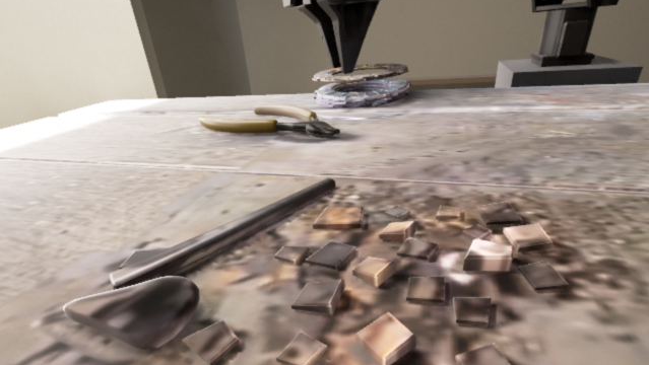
[INFO] the grey clutch plate located at (342,79) distance from the pad chip located at (310,352) (centimeters): 25.1
[INFO] the pad chip located at (310,352) or the grey clutch plate located at (342,79) in front: pad chip
[INFO] measured distance pixel (302,334) to pixel (582,13) (centimeters): 52.0
[INFO] depth of pixel (465,318) (centimeters): 7.3
[INFO] pixel (154,311) camera depth (centimeters): 8.0
